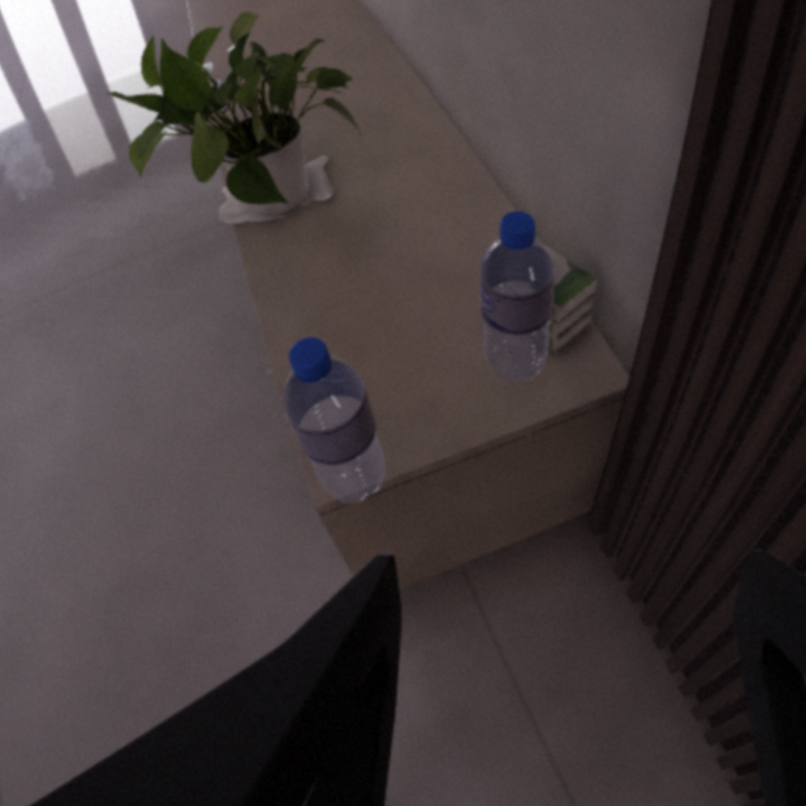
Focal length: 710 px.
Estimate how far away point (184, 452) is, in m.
1.000
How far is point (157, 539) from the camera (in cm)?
92.4
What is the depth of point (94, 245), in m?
1.256
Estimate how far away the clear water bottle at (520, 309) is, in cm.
64.0
